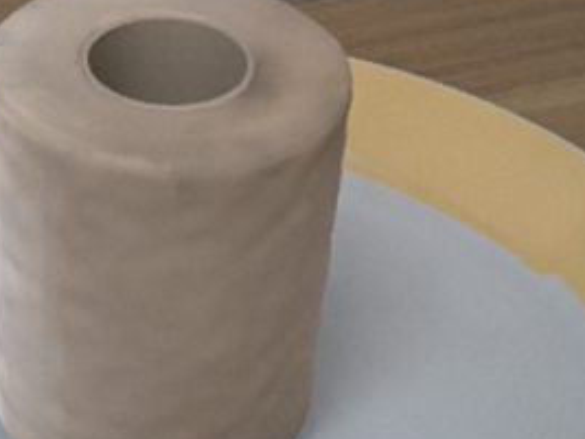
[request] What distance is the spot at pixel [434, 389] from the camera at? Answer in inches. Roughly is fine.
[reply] 14 inches
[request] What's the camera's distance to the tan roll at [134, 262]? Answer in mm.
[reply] 291 millimetres
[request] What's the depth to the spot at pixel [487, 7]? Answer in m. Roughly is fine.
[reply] 0.51 metres
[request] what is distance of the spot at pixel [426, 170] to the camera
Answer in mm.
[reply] 425 millimetres
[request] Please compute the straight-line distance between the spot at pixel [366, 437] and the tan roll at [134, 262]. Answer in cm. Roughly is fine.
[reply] 8 centimetres
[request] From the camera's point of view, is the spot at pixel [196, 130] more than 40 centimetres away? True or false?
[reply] False
